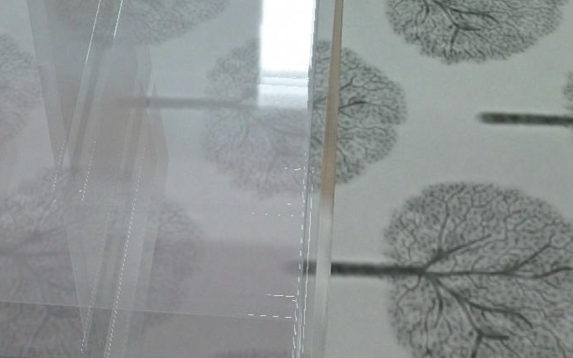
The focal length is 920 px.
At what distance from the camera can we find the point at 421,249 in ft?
0.66

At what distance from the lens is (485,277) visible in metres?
0.20

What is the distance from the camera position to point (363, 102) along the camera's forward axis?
0.738ft

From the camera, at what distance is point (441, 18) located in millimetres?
242

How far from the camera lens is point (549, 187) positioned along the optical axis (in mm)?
210

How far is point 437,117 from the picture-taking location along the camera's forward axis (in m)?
0.22

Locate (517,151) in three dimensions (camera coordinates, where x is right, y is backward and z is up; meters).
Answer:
(0.054, -0.216, 0.006)

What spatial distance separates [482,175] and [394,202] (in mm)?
22

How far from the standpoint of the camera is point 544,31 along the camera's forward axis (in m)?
0.24

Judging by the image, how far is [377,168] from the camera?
213 mm

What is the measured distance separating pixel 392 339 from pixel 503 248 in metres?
0.03

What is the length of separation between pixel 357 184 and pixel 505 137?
38 millimetres

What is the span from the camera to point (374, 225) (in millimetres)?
204

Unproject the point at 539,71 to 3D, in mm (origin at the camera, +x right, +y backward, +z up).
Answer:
(63, -231, 27)

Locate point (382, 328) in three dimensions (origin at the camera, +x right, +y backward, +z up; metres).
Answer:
(0.020, -0.189, -0.030)
